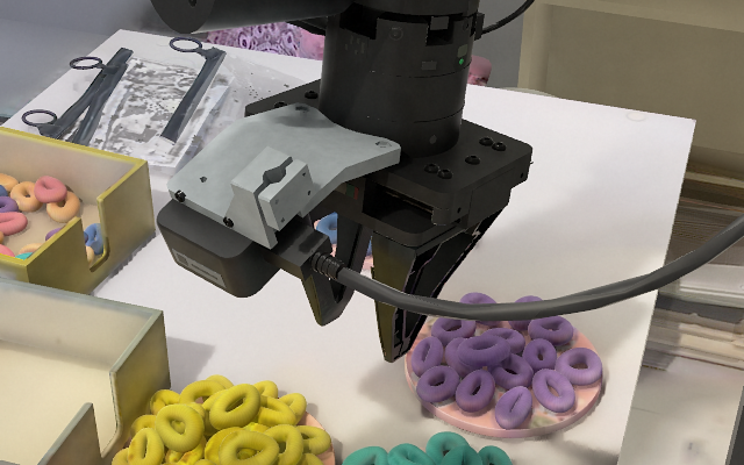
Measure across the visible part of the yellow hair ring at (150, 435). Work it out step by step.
Real size ~ 1.5 cm
Edges: (129, 446), (163, 446)
Apparent size = 163 - 129 = 34 px
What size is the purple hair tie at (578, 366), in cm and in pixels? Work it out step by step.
Real size ~ 2.4 cm
Edges: (554, 366), (601, 366)
Apparent size = 601 - 554 = 47 px
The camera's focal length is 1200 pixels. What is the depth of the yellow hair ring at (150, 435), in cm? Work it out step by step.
Depth = focal length * real size / apparent size = 1200 * 1.5 / 34 = 52.9 cm
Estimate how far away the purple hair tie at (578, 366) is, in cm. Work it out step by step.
Depth = focal length * real size / apparent size = 1200 * 2.4 / 47 = 61.3 cm
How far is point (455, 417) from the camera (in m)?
0.580
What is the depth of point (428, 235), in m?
0.450
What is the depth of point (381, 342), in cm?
50.5
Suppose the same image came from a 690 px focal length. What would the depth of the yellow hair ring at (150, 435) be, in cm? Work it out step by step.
Depth = focal length * real size / apparent size = 690 * 1.5 / 34 = 30.4 cm
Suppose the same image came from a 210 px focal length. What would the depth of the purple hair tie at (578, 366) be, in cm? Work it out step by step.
Depth = focal length * real size / apparent size = 210 * 2.4 / 47 = 10.7 cm
